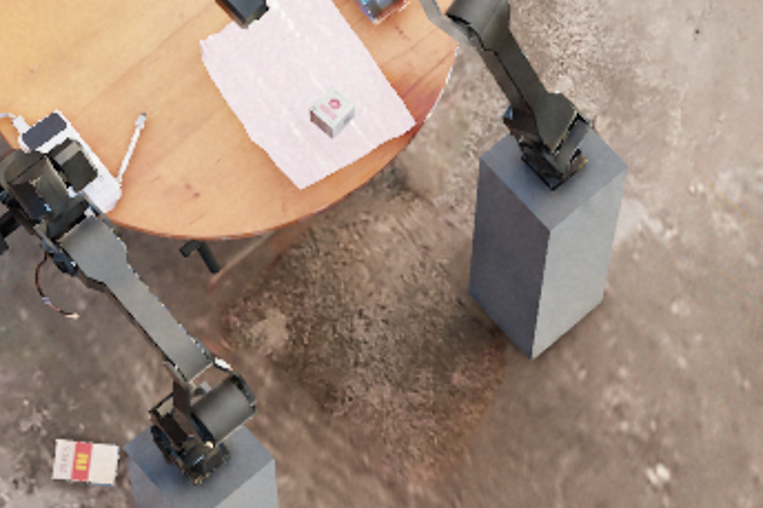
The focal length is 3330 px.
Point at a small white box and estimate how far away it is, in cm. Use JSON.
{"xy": [327, 114], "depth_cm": 443.2}
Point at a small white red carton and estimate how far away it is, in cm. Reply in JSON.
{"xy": [80, 469], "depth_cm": 489.2}
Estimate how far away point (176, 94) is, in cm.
450.2
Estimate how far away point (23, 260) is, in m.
5.025
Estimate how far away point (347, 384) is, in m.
4.927
